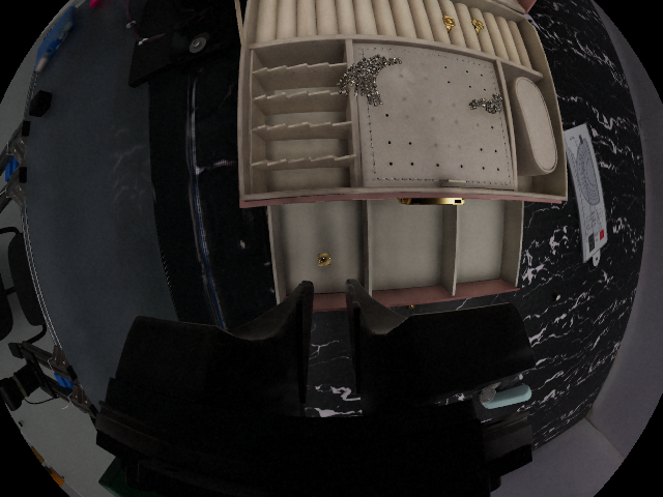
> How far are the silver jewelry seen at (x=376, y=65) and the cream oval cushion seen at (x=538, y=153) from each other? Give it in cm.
Roughly 12.1 centimetres in a straight line.
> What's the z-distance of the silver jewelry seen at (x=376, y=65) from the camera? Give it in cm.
The silver jewelry seen at (x=376, y=65) sits about 11.6 centimetres away.
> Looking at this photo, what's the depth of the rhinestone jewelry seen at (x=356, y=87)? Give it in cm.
Around 11.8 centimetres.
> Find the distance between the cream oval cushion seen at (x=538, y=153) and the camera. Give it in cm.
About 11.9 centimetres from the camera.
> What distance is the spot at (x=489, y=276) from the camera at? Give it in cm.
Estimated at 21.6 centimetres.
